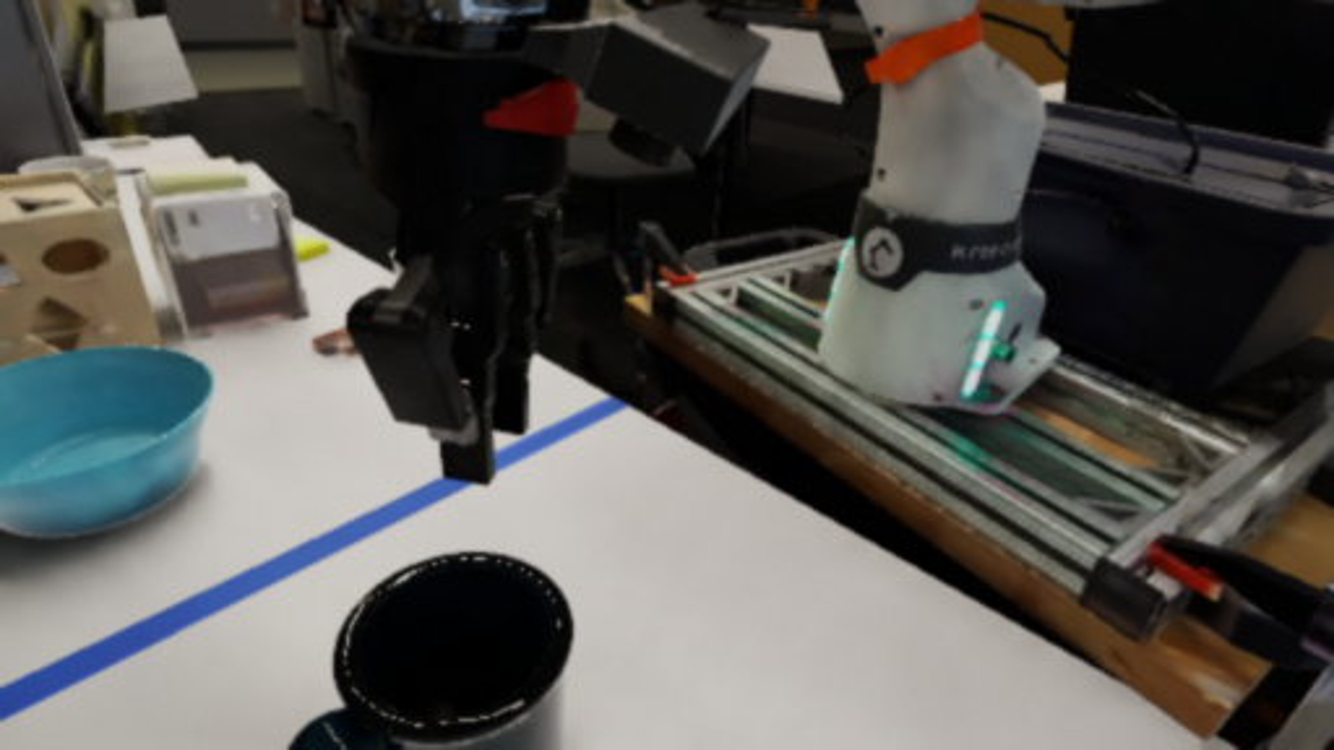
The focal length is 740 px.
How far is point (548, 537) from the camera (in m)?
0.524
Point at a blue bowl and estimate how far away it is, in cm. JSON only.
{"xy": [69, 444], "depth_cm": 57.0}
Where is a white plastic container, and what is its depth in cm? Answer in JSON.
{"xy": [220, 282], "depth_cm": 73.3}
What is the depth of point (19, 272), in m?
0.613
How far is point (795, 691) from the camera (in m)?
0.428
